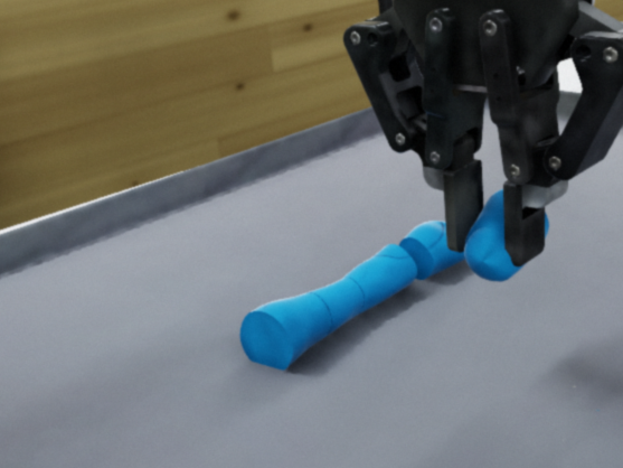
What distance separates the spot at pixel x=22, y=87 from the camera (centimetres)? Digits only.
=> 208.0
Taking 100cm as the threshold, is the spot at pixel x=67, y=122 beyond it from the camera? Write 1 for yes and 0 for no.
=> 1
Which is the more faraway one, the spot at pixel x=133, y=174 or the spot at pixel x=164, y=185?
=> spot at pixel x=133, y=174
What depth would a depth sensor at the camera report for the spot at pixel x=189, y=309 (centimetres)? Digits only.
=> 50.4
For this image, is the spot at pixel x=378, y=24 less than 20cm away from the camera? Write 1 for yes and 0 for no.
=> 0
From this vantage point, how far off is the spot at pixel x=525, y=335 (centimetres)? Digits only.
=> 44.0
